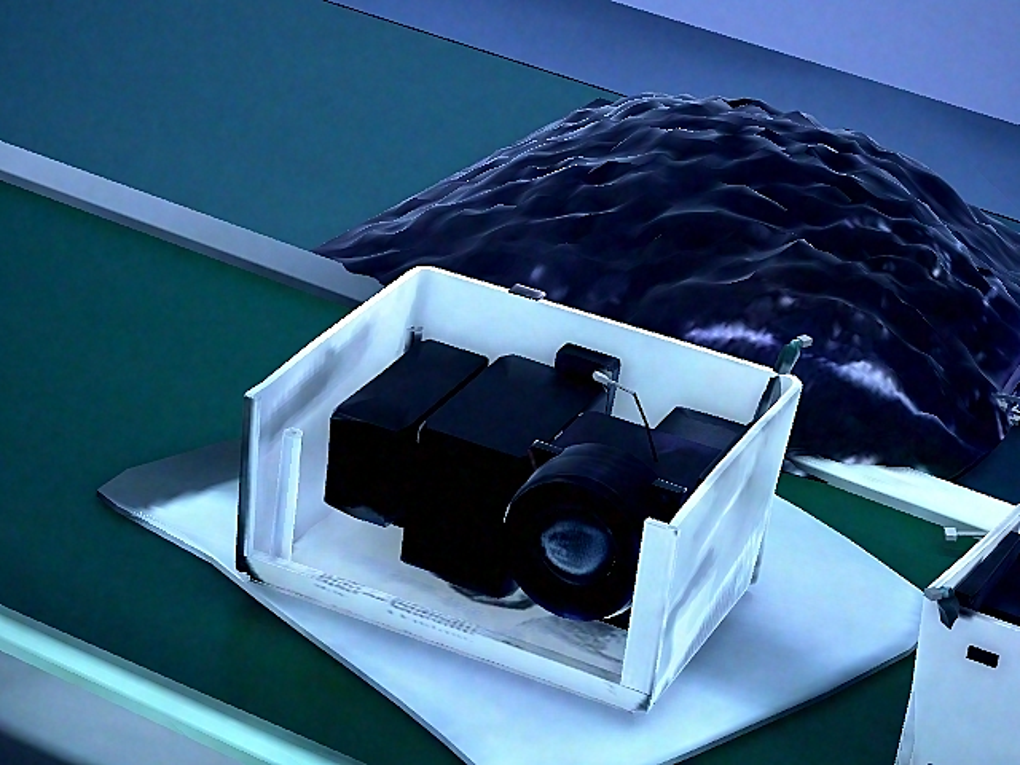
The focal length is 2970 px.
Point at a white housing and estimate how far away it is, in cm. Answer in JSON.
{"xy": [491, 536], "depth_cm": 149.5}
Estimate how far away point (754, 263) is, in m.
1.815
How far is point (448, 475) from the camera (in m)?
1.493
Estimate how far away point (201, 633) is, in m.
1.480
